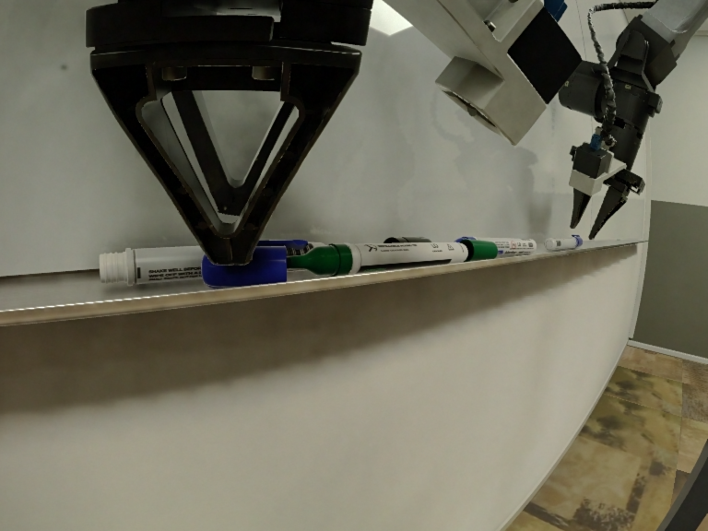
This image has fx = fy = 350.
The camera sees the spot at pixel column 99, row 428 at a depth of 15.1 centimeters.
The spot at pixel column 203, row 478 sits 19.7 centimeters from the camera.
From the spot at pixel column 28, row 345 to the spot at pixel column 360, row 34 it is 20.3 centimeters.
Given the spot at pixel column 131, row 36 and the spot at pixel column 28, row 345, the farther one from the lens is the spot at pixel column 28, row 345.
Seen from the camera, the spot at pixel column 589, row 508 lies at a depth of 75.3 centimeters.
